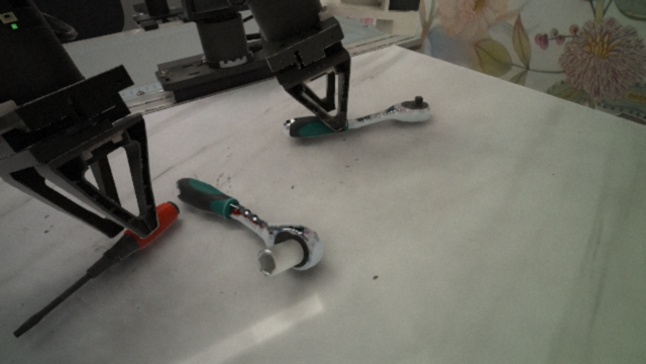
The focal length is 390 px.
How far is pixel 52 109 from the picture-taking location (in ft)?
0.646

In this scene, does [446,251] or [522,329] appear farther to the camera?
[446,251]

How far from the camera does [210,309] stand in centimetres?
23.5

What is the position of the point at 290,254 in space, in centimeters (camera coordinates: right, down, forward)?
(-1.9, 4.2, 22.9)

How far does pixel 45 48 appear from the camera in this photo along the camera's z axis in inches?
8.55

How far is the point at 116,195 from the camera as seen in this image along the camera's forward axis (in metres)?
0.288

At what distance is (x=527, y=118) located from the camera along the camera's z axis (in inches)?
15.26

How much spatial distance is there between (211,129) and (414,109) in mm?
223

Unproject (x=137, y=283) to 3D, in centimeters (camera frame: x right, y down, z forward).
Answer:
(-12.3, 6.7, 25.9)

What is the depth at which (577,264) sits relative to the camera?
9.27 inches

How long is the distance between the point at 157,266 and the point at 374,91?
32.5cm

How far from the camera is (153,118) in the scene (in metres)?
0.484

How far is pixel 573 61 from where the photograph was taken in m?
0.455

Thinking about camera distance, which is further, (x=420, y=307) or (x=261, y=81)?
(x=261, y=81)

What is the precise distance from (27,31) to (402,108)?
303mm

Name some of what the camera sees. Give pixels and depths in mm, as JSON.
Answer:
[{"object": "socket wrench", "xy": [302, 245], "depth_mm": 241}]

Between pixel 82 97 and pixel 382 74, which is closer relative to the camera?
pixel 82 97

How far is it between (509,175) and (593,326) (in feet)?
0.454
